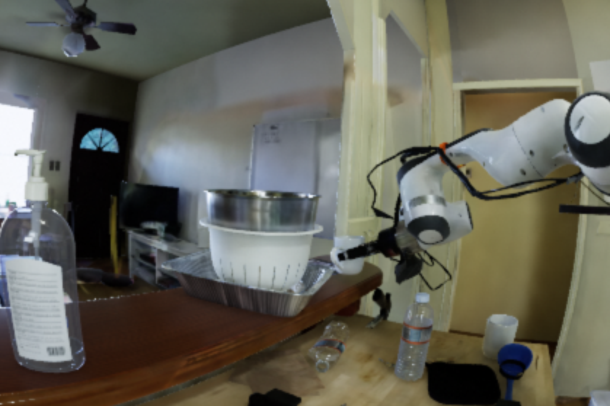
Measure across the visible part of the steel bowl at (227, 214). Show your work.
Real span ≈ 21.7 cm
Edge pixels: (206, 208), (315, 214)
Apparent span = √((315 − 206)² + (214 − 208)²) = 109 px
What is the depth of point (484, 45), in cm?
185.9
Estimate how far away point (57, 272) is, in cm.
27.5
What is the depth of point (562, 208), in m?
0.710
